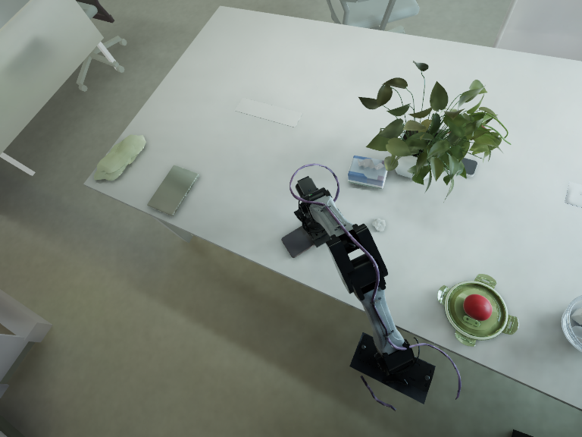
the pale green cloth @ (x=113, y=161) range from camera ... 1393 millimetres.
the pale green cloth @ (x=113, y=161)–the red tomato @ (x=483, y=309) distance ... 1443 millimetres.
closest between the green potted plant @ (x=413, y=152) and the surface at (x=547, y=90) ... The green potted plant @ (x=413, y=152).
the flat grey-green slab @ (x=168, y=193) camera range ... 1299 millimetres.
estimated depth of the clear container @ (x=566, y=325) ... 845 millimetres.
distance from camera to the green container lid @ (x=499, y=325) ... 924 millimetres.
